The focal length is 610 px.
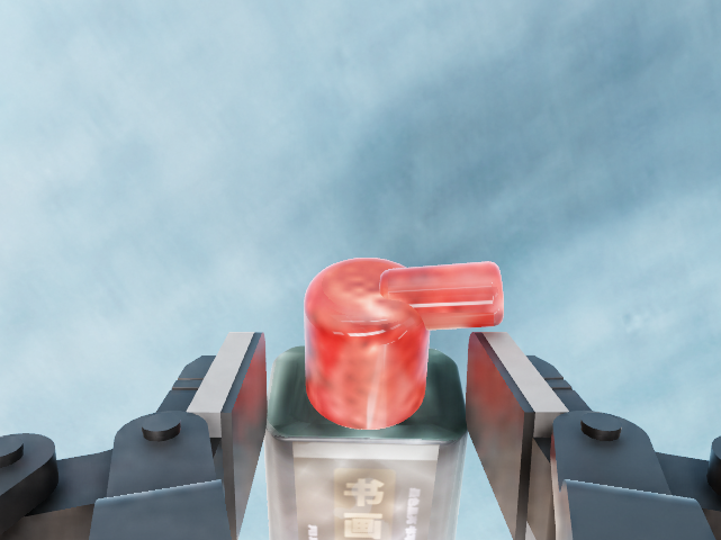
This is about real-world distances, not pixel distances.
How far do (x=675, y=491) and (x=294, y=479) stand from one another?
0.08 metres

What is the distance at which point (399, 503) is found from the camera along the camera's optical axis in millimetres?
137

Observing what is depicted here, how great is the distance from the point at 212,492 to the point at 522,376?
5.9cm

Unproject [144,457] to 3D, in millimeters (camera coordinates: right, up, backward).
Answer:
(-27, -23, -75)

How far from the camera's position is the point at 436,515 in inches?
5.50

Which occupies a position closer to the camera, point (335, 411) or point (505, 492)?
point (505, 492)

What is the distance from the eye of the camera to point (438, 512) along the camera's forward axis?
0.456ft

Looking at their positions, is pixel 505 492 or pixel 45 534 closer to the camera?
pixel 45 534

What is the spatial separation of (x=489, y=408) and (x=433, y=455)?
0.02 metres

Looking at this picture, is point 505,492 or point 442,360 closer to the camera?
point 505,492

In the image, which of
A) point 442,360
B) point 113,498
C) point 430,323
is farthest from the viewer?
point 442,360

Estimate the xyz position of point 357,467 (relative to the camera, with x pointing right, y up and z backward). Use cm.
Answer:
(-0.1, -4.2, -13.0)

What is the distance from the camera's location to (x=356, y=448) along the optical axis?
0.417 feet

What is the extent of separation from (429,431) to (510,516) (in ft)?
0.10

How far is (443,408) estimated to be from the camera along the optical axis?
0.436 feet

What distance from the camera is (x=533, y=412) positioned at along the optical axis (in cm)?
9.0

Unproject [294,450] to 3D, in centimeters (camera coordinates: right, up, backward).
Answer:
(-1.4, -3.8, -12.7)

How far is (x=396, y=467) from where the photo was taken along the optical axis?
0.427ft

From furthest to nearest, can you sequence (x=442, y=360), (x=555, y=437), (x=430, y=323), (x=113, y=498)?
(x=442, y=360) > (x=430, y=323) > (x=555, y=437) > (x=113, y=498)

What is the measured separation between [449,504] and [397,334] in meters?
0.05

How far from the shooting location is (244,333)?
120mm

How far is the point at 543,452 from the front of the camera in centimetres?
8.7

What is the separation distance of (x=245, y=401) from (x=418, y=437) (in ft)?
0.14
